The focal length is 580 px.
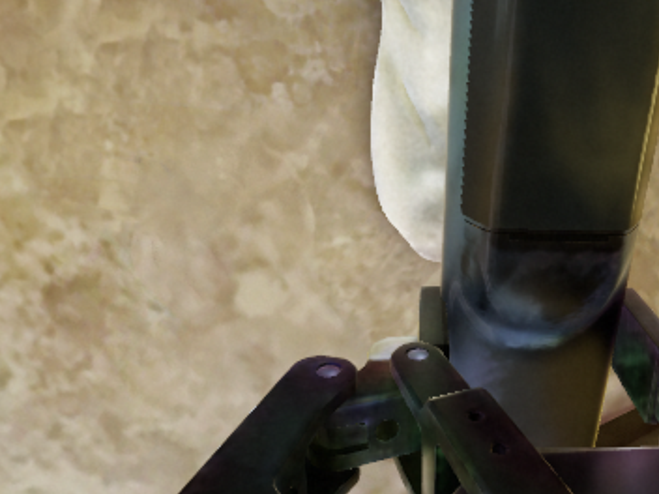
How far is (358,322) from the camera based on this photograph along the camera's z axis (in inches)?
10.86

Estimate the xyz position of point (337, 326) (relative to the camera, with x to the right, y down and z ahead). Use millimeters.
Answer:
(7, 37, 276)

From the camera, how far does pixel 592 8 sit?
104 mm

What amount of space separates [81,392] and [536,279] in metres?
0.223

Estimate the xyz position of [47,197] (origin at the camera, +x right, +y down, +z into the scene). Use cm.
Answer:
(-10.5, -1.9, 25.4)

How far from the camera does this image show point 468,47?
0.392 ft

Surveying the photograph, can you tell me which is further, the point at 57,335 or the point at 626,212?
the point at 57,335

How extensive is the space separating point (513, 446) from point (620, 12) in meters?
0.083

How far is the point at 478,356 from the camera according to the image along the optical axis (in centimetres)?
15.6

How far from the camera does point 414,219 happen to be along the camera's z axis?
0.832 feet

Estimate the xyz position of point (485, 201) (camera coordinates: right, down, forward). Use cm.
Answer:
(3.6, -1.0, 12.6)

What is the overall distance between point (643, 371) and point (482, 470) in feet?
0.244

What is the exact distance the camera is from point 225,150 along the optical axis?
0.816 ft

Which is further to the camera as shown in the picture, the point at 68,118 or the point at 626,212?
the point at 68,118

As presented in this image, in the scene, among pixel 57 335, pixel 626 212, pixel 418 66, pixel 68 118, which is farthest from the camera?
pixel 57 335

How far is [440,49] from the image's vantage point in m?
0.219

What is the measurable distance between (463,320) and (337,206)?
0.379ft

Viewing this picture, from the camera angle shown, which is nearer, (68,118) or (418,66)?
(418,66)

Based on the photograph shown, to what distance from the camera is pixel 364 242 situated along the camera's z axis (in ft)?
0.862

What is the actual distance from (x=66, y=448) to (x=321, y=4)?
224 millimetres

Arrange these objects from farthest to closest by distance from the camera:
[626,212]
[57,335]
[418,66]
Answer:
[57,335] → [418,66] → [626,212]

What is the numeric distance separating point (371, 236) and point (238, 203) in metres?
0.058

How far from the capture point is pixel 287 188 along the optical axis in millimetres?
254
